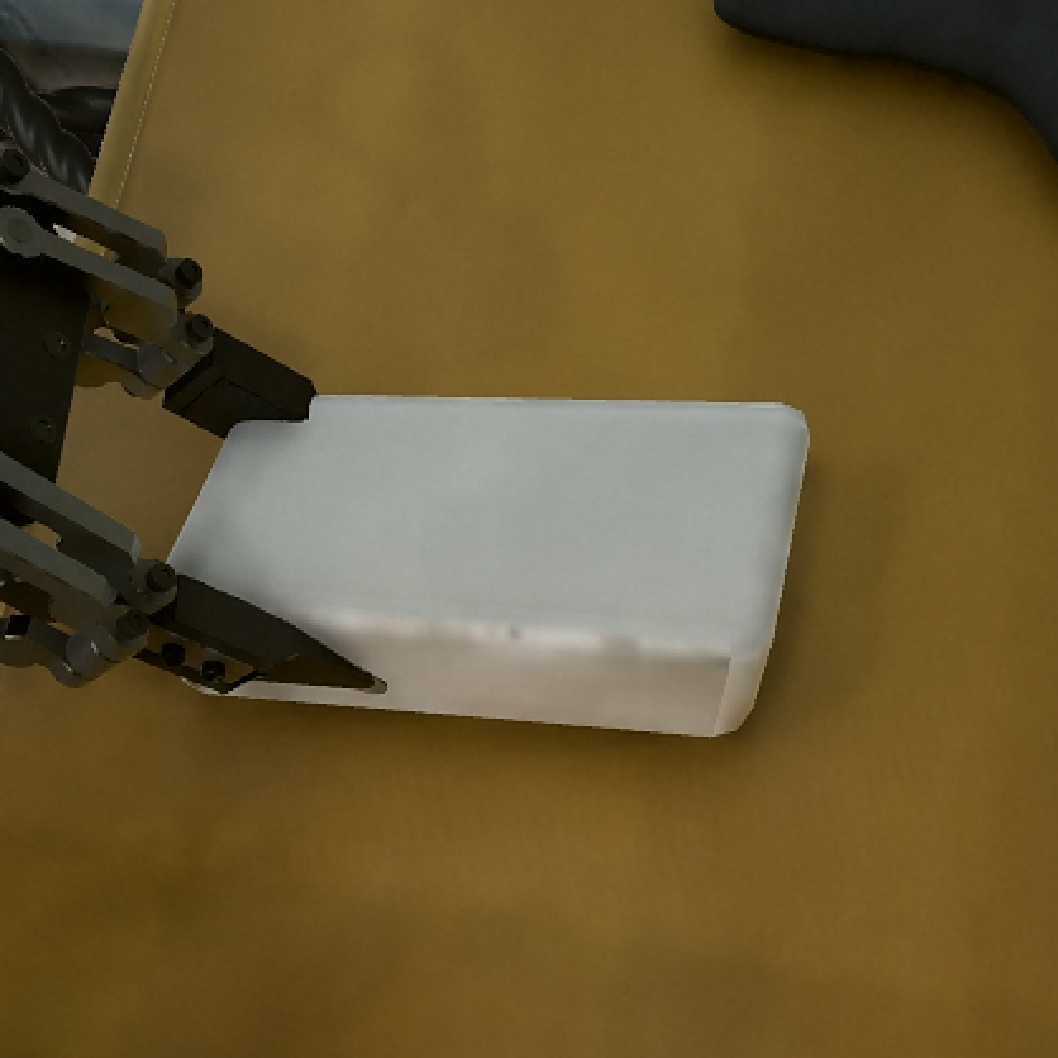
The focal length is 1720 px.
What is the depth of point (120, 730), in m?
0.42
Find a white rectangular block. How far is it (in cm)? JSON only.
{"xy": [593, 591], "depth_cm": 36.8}
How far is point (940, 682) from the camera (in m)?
0.42
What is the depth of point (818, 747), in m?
0.42
